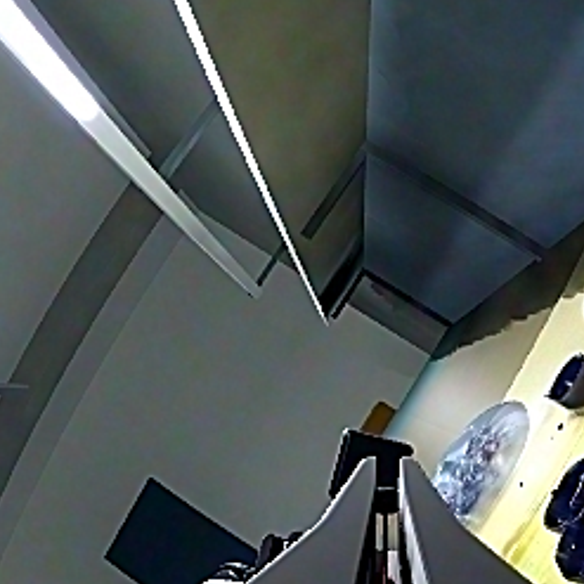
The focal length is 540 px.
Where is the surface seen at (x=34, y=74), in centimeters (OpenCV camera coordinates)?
(-42.9, -34.8, 77.6)

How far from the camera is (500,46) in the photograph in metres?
0.732

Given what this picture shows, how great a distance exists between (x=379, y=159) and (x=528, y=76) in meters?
0.611

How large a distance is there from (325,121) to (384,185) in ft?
1.969

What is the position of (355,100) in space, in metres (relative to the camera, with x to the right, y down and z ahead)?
(0.126, -0.404, 1.095)

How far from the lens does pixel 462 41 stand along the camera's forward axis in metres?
0.781

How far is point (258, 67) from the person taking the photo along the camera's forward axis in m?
0.671

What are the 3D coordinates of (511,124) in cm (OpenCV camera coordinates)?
(38.9, -31.0, 89.6)

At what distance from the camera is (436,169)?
126.3 centimetres

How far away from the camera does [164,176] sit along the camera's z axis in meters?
1.411

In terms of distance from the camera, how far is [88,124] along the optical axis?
0.973 metres

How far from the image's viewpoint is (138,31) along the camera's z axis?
1600 millimetres

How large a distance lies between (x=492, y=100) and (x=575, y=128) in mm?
159

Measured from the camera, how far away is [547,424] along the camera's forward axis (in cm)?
58.0

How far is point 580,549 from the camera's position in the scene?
1.004 feet
